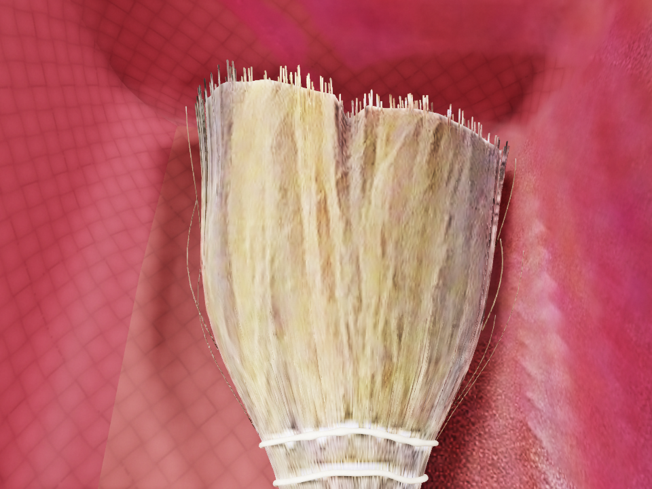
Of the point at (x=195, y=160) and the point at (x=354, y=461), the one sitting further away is the point at (x=195, y=160).
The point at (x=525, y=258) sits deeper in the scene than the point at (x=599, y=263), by 62 mm.
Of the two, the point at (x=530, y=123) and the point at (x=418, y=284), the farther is the point at (x=530, y=123).
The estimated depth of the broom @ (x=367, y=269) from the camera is 172 mm.
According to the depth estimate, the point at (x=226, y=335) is 158 mm from the camera.
